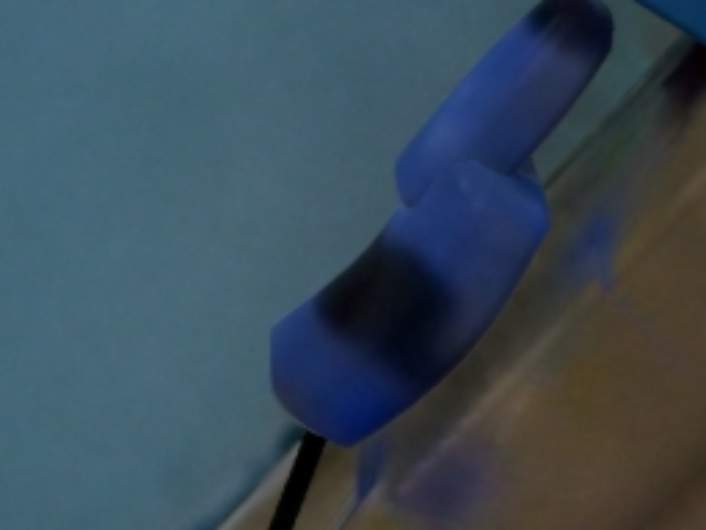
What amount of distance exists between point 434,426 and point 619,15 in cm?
7.8

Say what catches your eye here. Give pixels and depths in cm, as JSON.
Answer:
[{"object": "blue lumpy fixture", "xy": [486, 167], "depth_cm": 52.0}]

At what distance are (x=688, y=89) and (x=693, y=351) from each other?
4.4 cm

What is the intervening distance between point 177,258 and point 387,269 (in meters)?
0.06

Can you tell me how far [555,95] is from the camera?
1.688ft

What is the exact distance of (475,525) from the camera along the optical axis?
0.56 m

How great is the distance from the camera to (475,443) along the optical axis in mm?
548

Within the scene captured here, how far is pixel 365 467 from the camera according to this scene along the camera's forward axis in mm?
569

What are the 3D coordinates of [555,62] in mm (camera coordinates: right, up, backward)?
(32, 32, -513)

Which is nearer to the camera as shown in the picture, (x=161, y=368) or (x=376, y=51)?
(x=376, y=51)

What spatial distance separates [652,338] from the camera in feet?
1.76

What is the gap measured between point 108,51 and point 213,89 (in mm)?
19

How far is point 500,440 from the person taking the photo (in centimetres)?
54.8

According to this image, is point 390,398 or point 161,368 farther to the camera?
point 161,368

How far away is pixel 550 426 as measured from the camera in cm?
54.7

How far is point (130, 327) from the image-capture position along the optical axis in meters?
0.59

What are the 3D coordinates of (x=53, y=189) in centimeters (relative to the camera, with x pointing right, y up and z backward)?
(-5.3, 1.3, -57.0)

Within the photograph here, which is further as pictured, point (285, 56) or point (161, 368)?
point (161, 368)
